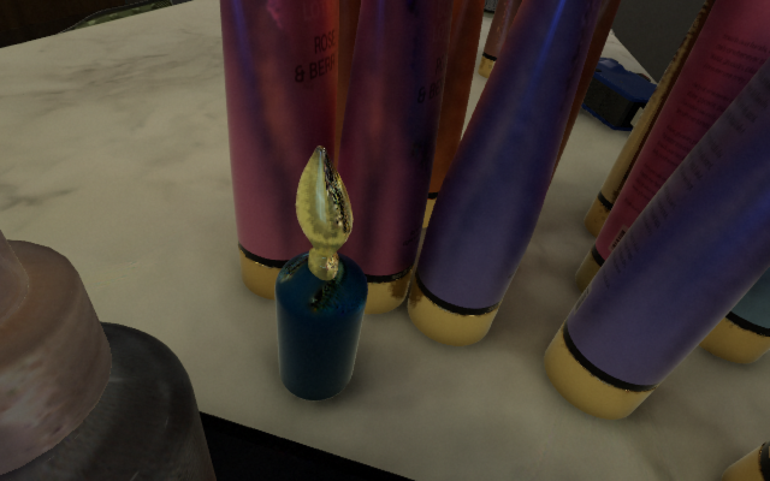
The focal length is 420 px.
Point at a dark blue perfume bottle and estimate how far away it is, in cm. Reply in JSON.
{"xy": [304, 350], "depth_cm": 16.1}
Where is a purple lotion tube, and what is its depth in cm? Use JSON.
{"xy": [610, 328], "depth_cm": 17.4}
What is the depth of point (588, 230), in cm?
32.5
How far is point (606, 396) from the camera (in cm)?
19.0
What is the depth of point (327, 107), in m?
0.18
